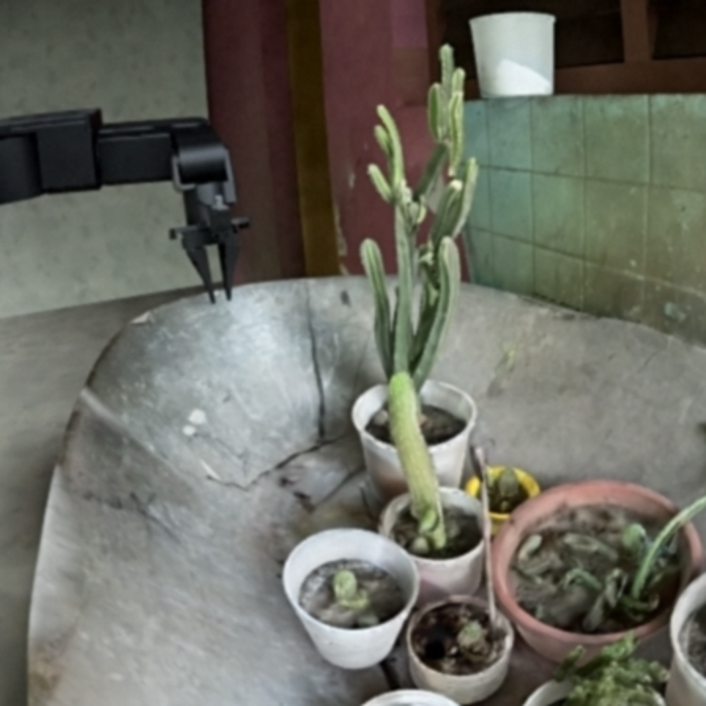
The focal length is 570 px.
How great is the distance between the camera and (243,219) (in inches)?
26.64

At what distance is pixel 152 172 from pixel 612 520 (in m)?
0.681

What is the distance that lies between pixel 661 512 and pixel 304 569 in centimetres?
32.8

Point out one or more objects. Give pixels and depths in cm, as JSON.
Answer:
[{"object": "terracotta pot", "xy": [557, 605], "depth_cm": 44.9}, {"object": "small pot", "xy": [448, 637], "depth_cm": 43.8}]

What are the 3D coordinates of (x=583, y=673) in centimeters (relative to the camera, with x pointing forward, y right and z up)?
(33.2, 15.0, -23.0)

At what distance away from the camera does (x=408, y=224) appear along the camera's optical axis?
1.744ft

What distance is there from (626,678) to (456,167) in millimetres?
435

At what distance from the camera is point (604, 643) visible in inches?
14.51

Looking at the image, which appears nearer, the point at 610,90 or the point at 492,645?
the point at 492,645

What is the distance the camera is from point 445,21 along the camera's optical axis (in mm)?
1007

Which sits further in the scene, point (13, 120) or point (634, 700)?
point (13, 120)

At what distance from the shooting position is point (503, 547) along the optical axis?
494mm

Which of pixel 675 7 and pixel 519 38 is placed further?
pixel 519 38

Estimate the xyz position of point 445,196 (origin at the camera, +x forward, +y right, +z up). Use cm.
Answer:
(49.0, 8.3, 14.0)

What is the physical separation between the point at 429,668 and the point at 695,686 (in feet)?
0.652

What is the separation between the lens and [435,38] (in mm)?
1021

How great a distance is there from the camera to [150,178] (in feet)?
2.292

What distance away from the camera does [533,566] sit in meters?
0.491
